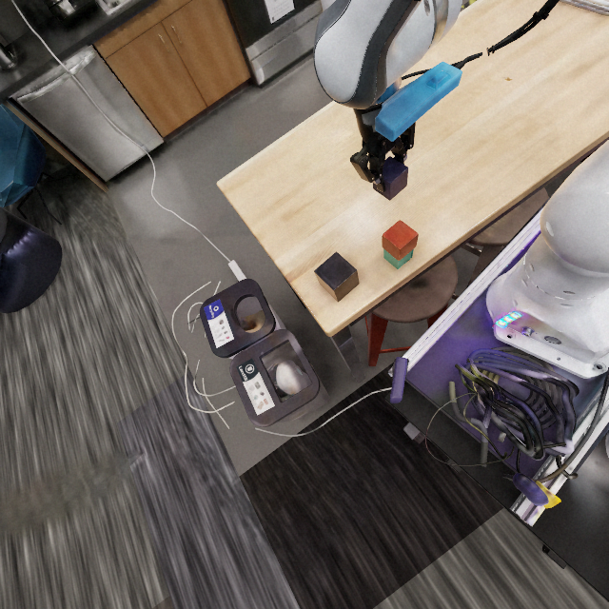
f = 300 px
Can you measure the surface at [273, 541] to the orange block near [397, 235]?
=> Around 1499 mm, point to point.
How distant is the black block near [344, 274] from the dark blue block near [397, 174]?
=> Straight line: 216 mm.
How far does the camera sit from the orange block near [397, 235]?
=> Roughly 607 mm.
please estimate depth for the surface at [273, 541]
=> Looks like 1399 mm.
